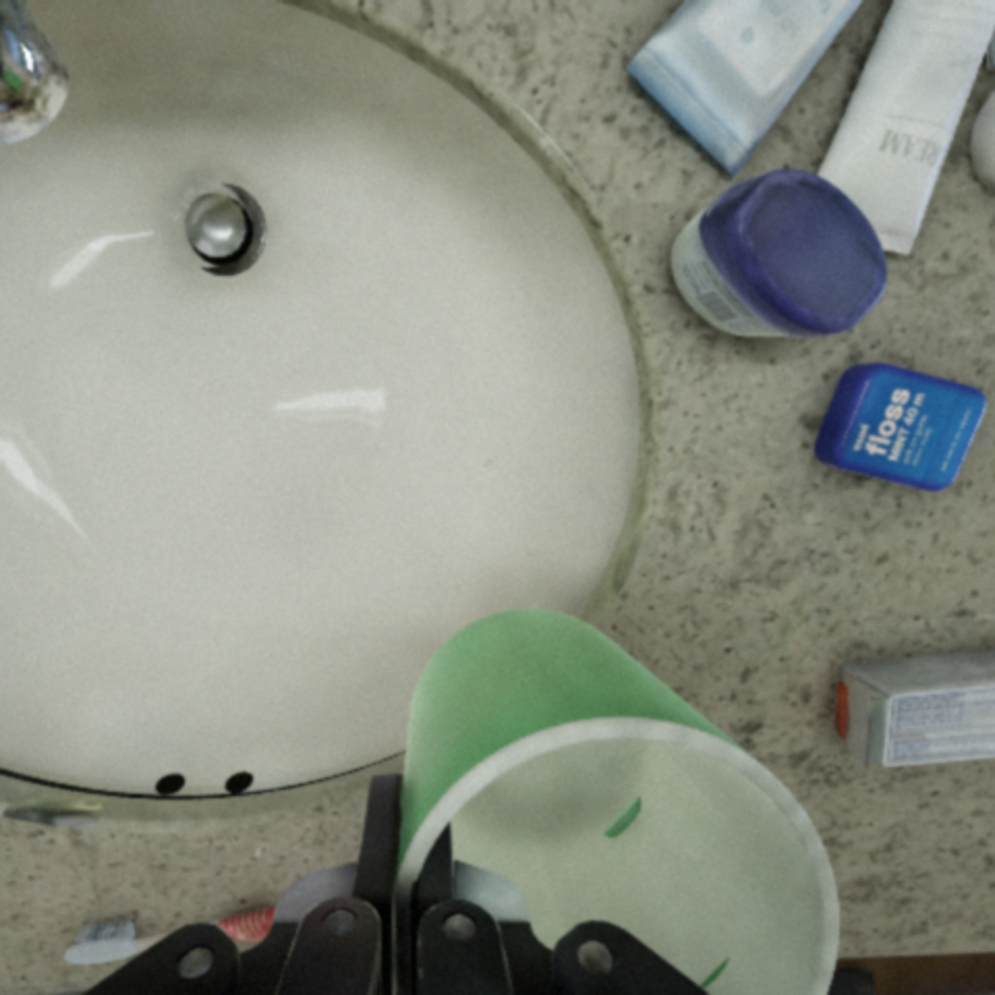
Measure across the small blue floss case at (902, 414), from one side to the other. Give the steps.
Actual span ≈ 4.2 cm
Opposite edges: (885, 480), (914, 371)
Span in the image = √((914 - 885)² + (480 - 371)²) = 113 px
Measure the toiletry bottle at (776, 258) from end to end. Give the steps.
Actual span ≈ 5.7 cm
Opposite edges: (715, 197), (847, 329)
Span in the image = √((847 - 715)² + (329 - 197)²) = 187 px
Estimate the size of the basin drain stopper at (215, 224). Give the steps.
Actual span ≈ 3.5 cm
Opposite edges: (193, 246), (236, 204)
Span in the image = √((236 - 193)² + (246 - 204)²) = 60 px
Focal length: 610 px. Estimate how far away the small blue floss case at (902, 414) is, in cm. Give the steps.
Depth = focal length · actual span / span in the image = 610 · 4.2 / 113 = 22.7 cm
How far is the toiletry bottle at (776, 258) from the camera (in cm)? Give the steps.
Depth = focal length · actual span / span in the image = 610 · 5.7 / 187 = 18.6 cm
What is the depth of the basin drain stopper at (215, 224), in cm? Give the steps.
Depth = focal length · actual span / span in the image = 610 · 3.5 / 60 = 35.6 cm
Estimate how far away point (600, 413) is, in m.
0.302
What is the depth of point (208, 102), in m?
0.331
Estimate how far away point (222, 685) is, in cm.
36.7
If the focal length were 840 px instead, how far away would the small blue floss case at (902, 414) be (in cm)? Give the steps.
Depth = focal length · actual span / span in the image = 840 · 4.2 / 113 = 31.2 cm
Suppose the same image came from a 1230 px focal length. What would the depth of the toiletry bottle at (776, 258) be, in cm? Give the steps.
Depth = focal length · actual span / span in the image = 1230 · 5.7 / 187 = 37.5 cm
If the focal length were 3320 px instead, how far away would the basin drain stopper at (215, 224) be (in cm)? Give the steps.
Depth = focal length · actual span / span in the image = 3320 · 3.5 / 60 = 193.7 cm
